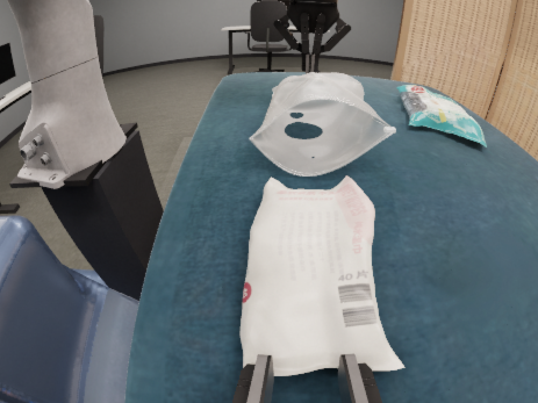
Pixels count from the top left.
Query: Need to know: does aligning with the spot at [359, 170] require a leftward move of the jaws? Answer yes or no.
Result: No.
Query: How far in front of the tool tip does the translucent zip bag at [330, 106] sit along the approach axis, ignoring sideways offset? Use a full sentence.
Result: Looking down the gripper's axis, the fingertips are behind the translucent zip bag at [330, 106] by 0.373m.
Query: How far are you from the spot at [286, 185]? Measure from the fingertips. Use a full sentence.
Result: The gap from the gripper tips to the spot at [286, 185] is around 0.195m.
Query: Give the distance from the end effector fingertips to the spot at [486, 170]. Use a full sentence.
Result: The straight-line distance between the gripper tips and the spot at [486, 170] is 0.397m.
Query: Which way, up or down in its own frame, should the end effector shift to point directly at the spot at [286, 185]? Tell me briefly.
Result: Go up.
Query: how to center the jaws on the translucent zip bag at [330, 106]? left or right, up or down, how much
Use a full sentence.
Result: To aim the arm at the translucent zip bag at [330, 106], jog it 0.050m to the right and 0.183m up.
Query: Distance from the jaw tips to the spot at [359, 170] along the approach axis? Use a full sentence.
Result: Measured along the approach axis, the fingertips are short of the spot at [359, 170] by 0.218m.
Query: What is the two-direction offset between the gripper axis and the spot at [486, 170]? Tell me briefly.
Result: You'd move 0.294m to the right and 0.084m up.
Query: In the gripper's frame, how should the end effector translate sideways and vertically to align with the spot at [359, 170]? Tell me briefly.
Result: It's 0.068m to the right and 0.081m up.
